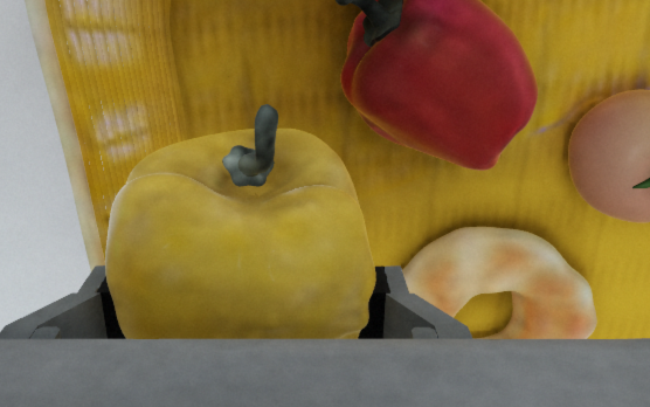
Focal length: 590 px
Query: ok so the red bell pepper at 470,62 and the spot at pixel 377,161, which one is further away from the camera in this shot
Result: spot at pixel 377,161
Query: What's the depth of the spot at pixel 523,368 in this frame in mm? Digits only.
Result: 115
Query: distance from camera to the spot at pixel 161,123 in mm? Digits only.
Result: 266
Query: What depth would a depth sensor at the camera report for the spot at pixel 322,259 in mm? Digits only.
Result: 130
